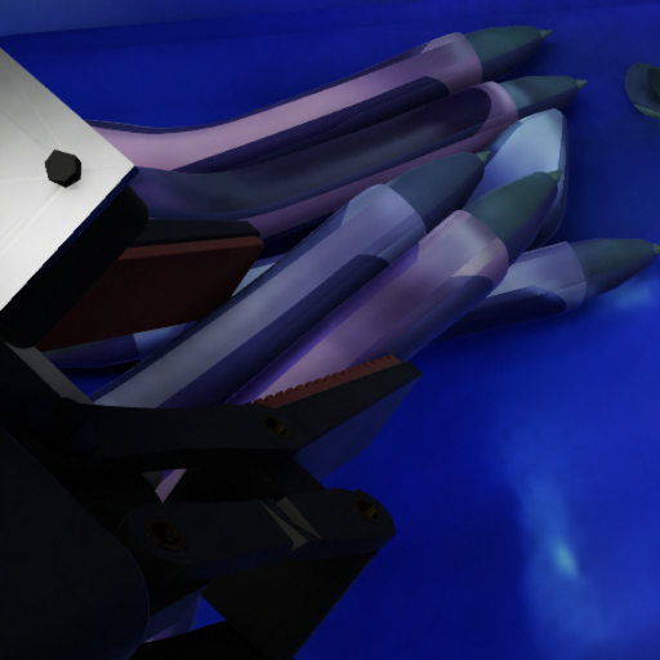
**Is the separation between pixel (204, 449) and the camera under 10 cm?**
no

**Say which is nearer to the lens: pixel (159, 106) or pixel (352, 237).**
pixel (352, 237)

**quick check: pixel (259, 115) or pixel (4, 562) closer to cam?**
pixel (4, 562)

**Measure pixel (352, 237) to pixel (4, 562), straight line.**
about 17.3 cm

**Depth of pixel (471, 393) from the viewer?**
about 38.5 cm

